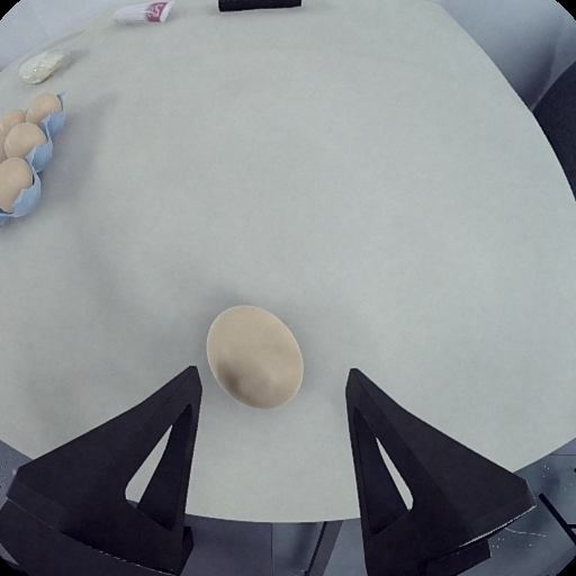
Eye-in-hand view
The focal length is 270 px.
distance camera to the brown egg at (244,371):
10.1 centimetres.
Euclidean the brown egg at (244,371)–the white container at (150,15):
50.3 centimetres.
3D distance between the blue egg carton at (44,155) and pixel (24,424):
23.1 centimetres.
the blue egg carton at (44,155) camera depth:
15.4 centimetres.
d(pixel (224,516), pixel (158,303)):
13.6 centimetres.
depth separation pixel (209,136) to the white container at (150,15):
4.8 centimetres.
